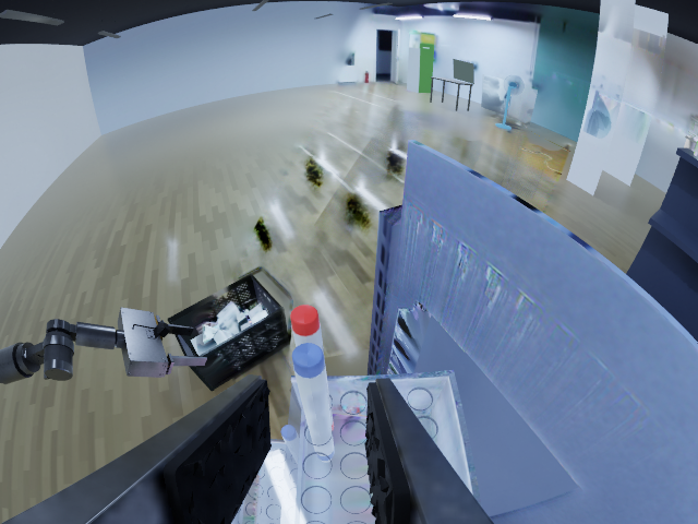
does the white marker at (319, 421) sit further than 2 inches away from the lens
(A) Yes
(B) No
A
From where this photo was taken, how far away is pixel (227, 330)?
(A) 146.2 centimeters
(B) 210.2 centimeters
A
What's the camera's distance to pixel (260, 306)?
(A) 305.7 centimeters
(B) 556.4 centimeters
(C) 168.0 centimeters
C
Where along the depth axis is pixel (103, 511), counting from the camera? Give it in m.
0.017 meters
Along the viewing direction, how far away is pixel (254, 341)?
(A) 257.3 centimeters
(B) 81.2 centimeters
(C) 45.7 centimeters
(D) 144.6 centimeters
D
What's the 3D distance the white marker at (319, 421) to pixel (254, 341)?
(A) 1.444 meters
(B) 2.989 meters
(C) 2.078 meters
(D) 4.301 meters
A
